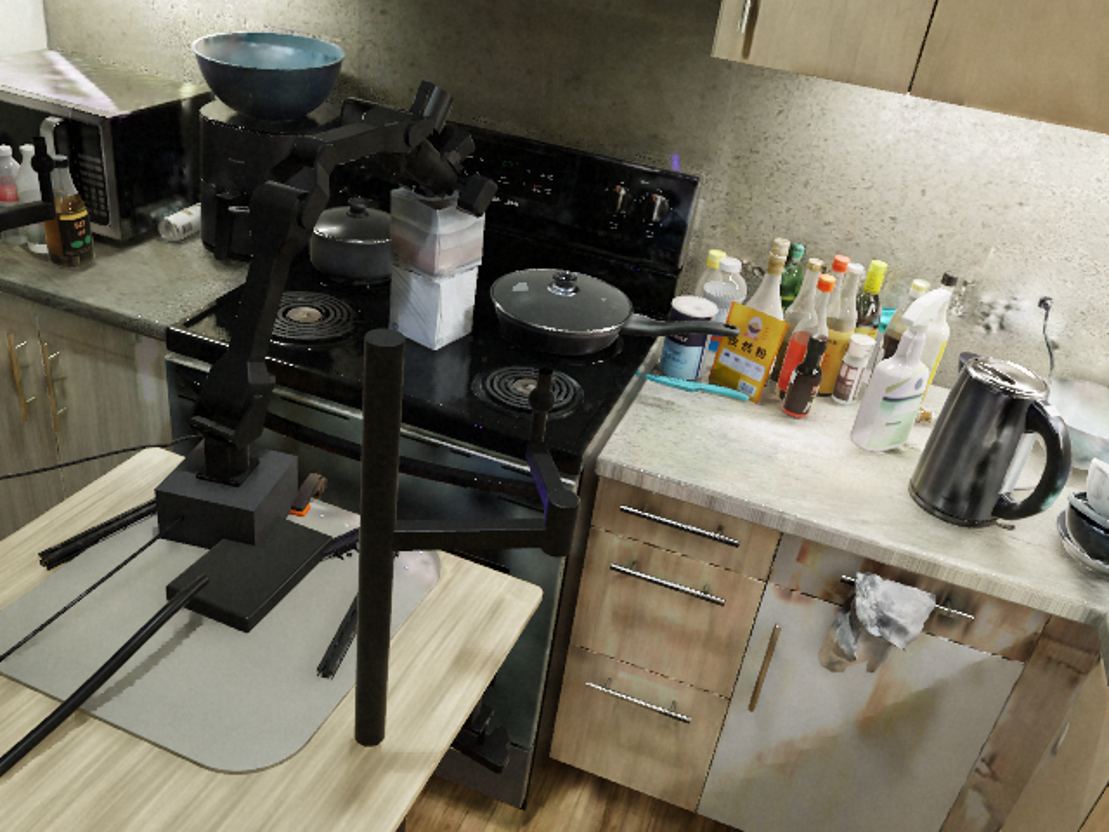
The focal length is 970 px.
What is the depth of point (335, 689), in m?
1.15
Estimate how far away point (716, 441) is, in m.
1.67
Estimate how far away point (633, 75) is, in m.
1.89
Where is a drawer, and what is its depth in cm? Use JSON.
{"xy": [711, 614], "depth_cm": 169.2}
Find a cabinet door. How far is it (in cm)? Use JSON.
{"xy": [784, 702], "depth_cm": 172.7}
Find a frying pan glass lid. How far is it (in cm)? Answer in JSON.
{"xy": [586, 307], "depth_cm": 173.9}
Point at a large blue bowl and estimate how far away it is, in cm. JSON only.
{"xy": [311, 70], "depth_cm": 186.0}
